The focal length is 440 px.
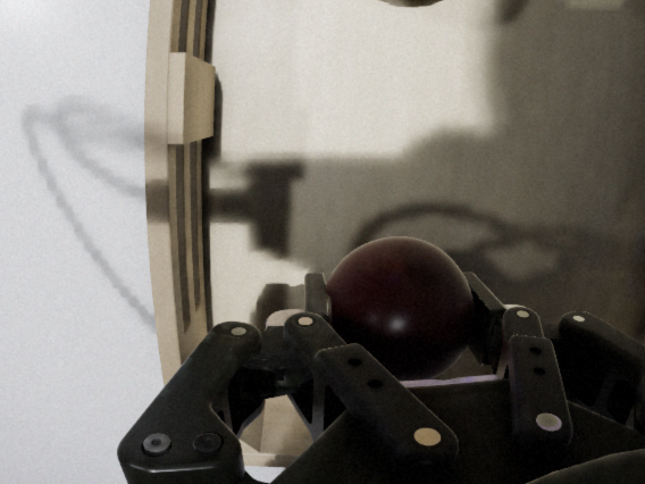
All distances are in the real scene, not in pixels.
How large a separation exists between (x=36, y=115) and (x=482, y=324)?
0.218 meters

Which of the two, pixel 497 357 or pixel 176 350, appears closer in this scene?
pixel 497 357

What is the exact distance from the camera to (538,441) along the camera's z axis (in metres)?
0.068

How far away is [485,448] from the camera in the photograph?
75mm

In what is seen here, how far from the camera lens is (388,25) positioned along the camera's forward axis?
0.555 ft

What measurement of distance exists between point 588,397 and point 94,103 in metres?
0.230

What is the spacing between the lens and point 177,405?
0.272ft

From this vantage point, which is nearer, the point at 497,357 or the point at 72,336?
the point at 497,357

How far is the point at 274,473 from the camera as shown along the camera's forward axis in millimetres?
245

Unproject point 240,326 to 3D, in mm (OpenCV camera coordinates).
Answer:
(-23, 23, 116)

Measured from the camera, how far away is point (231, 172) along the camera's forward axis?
7.28 inches

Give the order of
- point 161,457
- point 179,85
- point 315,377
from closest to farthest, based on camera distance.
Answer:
1. point 161,457
2. point 315,377
3. point 179,85

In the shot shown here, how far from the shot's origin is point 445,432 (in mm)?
72

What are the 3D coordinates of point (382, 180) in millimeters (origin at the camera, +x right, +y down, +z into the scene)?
(26, -27, 189)

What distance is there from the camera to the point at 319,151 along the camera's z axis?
18.4cm

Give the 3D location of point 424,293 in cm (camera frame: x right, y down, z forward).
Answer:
(3.1, 1.6, 13.1)

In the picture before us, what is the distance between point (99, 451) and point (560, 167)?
31.8 cm

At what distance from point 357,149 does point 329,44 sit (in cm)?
4.7

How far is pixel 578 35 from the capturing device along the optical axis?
0.171 meters

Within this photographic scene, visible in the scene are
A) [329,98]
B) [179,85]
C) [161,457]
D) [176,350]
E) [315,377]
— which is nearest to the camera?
[161,457]

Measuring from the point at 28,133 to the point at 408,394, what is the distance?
0.208 metres

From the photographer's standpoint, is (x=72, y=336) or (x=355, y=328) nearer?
(x=355, y=328)

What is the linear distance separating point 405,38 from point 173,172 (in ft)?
0.366
